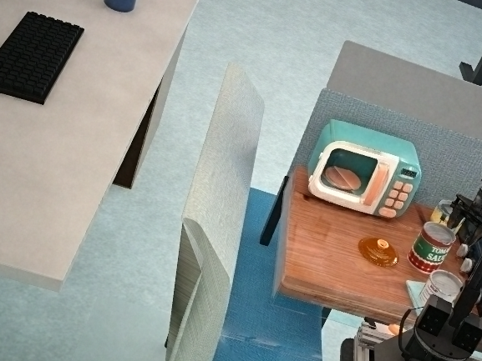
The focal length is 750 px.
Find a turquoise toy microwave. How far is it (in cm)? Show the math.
Position in the image: (366, 161)
Opposite edges: (312, 154), (418, 186)
Span in the image = √((418 - 312)² + (186 - 154)²) = 111 px
Real span ≈ 23.1 cm
Depth = focal length · real span / span in the image = 750 · 23.1 / 111 = 156.1 cm
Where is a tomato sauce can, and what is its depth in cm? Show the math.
Position in the image: (428, 262)
Opposite edges: (413, 244), (443, 260)
Span in the image = √((443 - 413)² + (260 - 244)²) = 34 px
Real span ≈ 6.7 cm
Depth = focal length · real span / span in the image = 750 · 6.7 / 34 = 147.8 cm
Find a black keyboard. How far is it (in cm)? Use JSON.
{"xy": [31, 69], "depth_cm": 151.0}
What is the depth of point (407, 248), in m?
1.554
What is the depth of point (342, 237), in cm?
150.5
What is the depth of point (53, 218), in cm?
121.0
